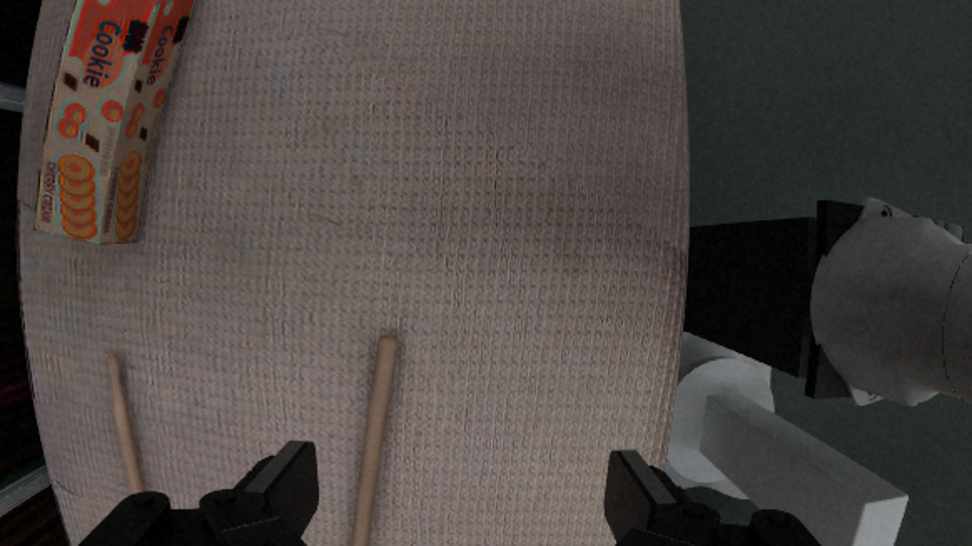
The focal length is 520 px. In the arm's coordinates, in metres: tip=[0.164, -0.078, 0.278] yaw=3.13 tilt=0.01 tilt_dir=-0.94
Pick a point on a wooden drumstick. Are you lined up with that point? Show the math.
Wooden drumstick: at (383, 369)
Going straight down, the gripper lands at: (469, 339)
Gap right in the image ≈ -0.062 m
Gap up in the image ≈ -0.022 m
Image right, in the arm's axes = (cos(yaw), sin(yaw)) = (cos(3.13), sin(3.13)) = (-1.000, 0.012)
Image up, in the arm's axes = (-sin(yaw), cos(yaw)) = (-0.012, -1.000)
Move = gap right × image right + gap up × image up = -0.062 × (-1.000, 0.012) + (-0.022) × (-0.012, -1.000) = (0.062, 0.021) m
Goal = tip + move = (0.164, -0.078) + (0.062, 0.021) = (0.226, -0.057) m
Distance to move = √(0.062² + 0.021²) = 0.065 m
Lined up (within 0.02 m)? 0.065 ≥ 0.02, so no
